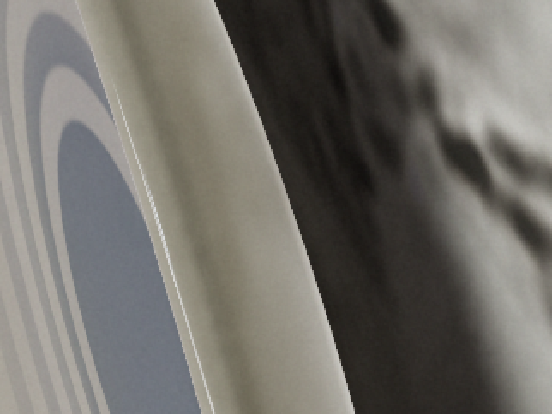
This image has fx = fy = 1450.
- point (151, 173) to point (321, 2) dist (mm): 34
- point (19, 166) depth (from camera) (mm): 209
- nearer of point (136, 360) and point (151, 173): point (151, 173)
- camera depth of point (477, 372) (mm): 105
- depth reading for point (391, 170) (mm): 110
